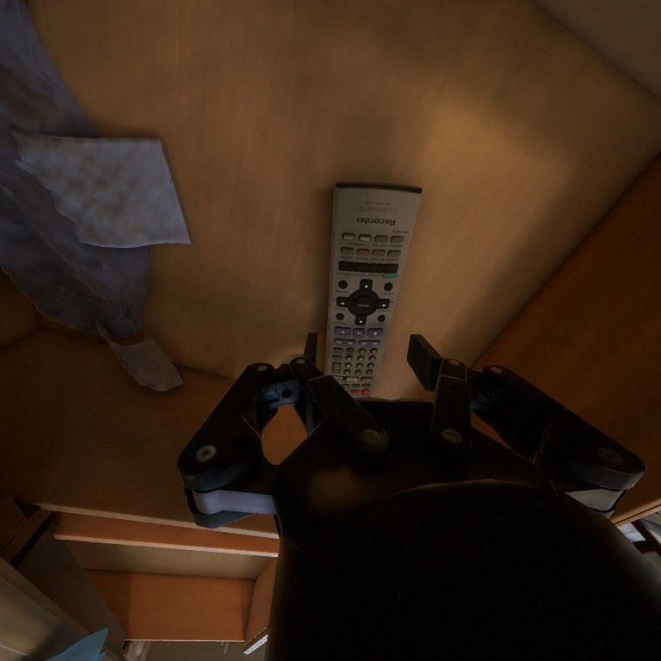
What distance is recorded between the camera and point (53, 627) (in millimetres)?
159

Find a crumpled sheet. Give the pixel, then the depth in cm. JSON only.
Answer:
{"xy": [85, 246], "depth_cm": 15.9}

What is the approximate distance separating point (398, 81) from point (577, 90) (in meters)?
0.105

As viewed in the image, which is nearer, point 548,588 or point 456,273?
point 548,588

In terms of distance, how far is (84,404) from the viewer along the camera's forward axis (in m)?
0.185

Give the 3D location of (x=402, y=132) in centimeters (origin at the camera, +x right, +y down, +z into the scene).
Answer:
(4.5, -12.3, 14.9)

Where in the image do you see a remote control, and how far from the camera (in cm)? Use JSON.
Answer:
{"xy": [385, 209], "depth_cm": 14.3}

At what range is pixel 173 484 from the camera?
0.547ft

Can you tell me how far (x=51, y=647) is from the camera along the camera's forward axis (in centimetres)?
16.7

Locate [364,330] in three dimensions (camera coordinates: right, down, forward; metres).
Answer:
(0.028, 0.000, 0.197)

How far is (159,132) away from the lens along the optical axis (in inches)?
5.80

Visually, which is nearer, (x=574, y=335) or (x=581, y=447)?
(x=581, y=447)

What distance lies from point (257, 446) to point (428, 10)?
0.218m

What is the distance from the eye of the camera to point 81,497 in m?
0.146

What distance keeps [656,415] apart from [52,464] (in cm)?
35.1

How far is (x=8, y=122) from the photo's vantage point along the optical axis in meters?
0.125

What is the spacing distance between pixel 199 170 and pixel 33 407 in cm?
20.4

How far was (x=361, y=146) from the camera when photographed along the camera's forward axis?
15.2 centimetres

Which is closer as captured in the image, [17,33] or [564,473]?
[564,473]
